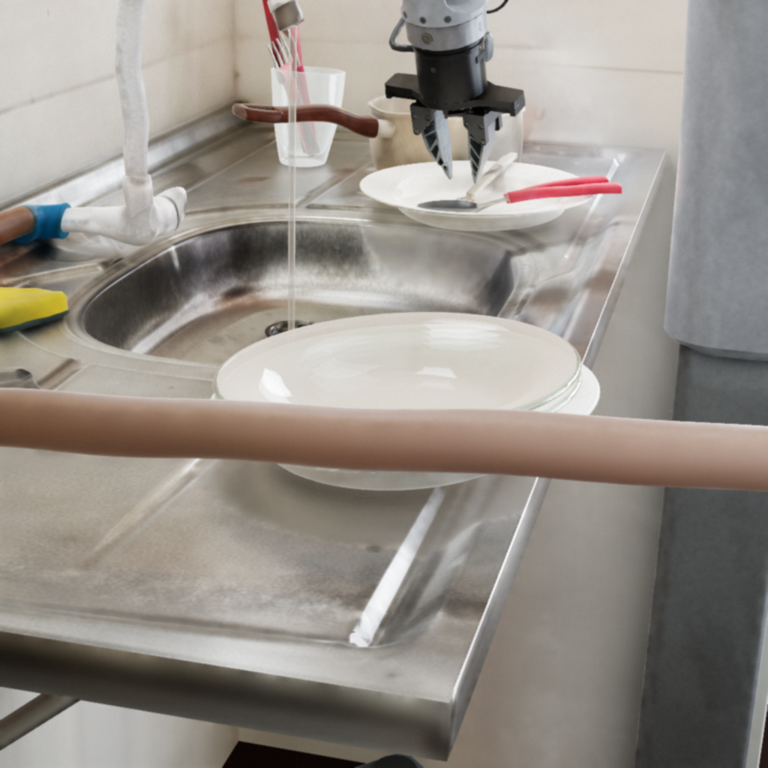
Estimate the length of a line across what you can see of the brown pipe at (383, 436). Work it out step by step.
Actual span: about 2.5 cm
Opposite edges: (382, 471), (385, 408)
Apparent span = sqrt((385 - 382)^2 + (471 - 408)^2) = 63 px
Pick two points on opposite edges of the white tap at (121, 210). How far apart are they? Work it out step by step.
Actual span: about 12.2 cm
Opposite edges: (36, 210), (176, 210)
Apparent span = 176 - 36 = 140 px
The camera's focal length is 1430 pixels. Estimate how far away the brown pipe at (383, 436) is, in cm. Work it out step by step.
Distance from the camera = focal length * actual span / apparent span = 1430 * 2.5 / 63 = 56.7 cm
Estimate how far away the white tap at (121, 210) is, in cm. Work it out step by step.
Distance from the camera = focal length * actual span / apparent span = 1430 * 12.2 / 140 = 124.6 cm
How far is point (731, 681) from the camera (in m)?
1.262
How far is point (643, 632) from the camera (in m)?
1.941
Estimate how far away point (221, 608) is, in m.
0.678
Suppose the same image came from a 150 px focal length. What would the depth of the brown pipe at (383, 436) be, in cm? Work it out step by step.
Distance from the camera = focal length * actual span / apparent span = 150 * 2.5 / 63 = 6.0 cm
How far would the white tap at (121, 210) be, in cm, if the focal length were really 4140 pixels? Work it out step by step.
Distance from the camera = focal length * actual span / apparent span = 4140 * 12.2 / 140 = 360.8 cm
